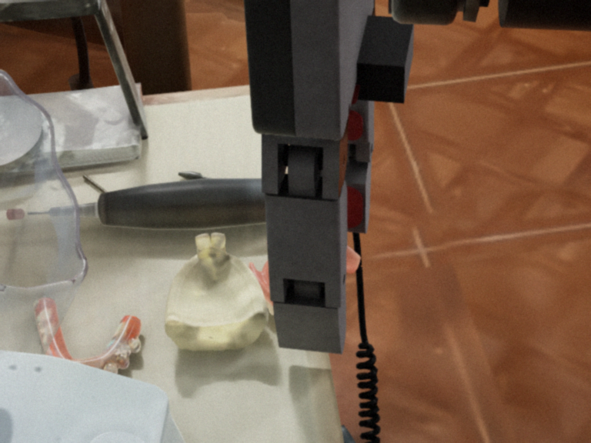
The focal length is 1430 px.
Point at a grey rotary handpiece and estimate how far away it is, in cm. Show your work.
Location: (215, 194)
Edge pixels: (169, 182), (174, 229)
Size in the image = √((174 - 169)² + (229 - 182)²) = 47 px
Physical size ≈ 2.8 cm
Depth = focal length × physical size / size in the image = 1430 × 2.8 / 47 = 85.2 cm
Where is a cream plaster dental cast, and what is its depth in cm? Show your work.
Location: (233, 312)
Edge pixels: (216, 233), (216, 350)
Size in the image = 350 - 233 = 117 px
Physical size ≈ 6.6 cm
Depth = focal length × physical size / size in the image = 1430 × 6.6 / 117 = 80.7 cm
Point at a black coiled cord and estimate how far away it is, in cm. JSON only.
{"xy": [361, 354], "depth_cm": 89.9}
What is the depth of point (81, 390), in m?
0.673
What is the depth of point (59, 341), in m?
0.782
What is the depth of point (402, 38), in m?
0.691
